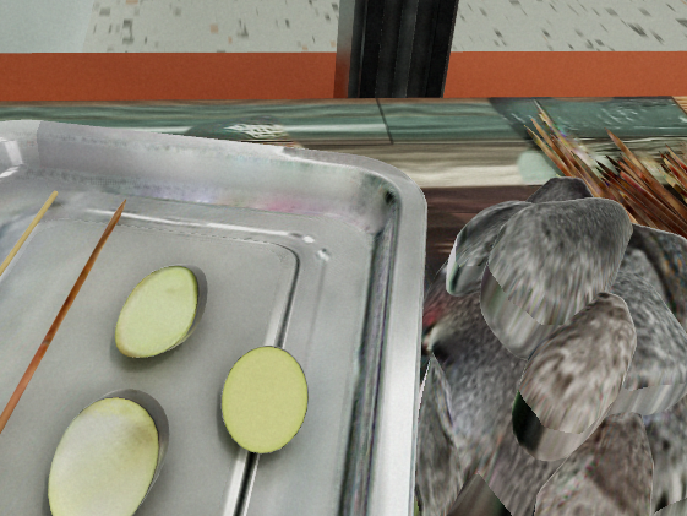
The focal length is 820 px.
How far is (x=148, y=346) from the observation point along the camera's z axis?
272mm

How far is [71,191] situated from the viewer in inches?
13.98

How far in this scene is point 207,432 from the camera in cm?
25.7

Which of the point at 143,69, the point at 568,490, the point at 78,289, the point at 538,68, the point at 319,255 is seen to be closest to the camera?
the point at 568,490

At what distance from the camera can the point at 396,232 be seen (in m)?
0.319

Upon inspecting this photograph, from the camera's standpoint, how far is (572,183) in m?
0.332

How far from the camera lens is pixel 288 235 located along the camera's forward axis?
1.118ft

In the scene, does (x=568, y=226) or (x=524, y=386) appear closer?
(x=524, y=386)

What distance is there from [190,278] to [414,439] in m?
0.106

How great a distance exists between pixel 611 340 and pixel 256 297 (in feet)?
0.414

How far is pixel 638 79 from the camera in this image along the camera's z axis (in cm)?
114.7

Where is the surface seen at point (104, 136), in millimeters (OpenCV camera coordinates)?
(-105, -53, 359)

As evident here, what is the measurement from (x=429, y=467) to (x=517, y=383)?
47mm

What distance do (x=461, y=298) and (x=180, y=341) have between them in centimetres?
9.9

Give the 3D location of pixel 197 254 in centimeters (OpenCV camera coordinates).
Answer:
(-5.8, -0.1, 32.4)

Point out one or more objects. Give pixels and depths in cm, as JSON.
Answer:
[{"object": "eggplant slice", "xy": [277, 398], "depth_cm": 26.0}, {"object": "wooden skewer", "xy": [43, 210], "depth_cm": 33.8}]

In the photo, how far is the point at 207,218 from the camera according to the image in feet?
1.136

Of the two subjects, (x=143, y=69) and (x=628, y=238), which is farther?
(x=143, y=69)
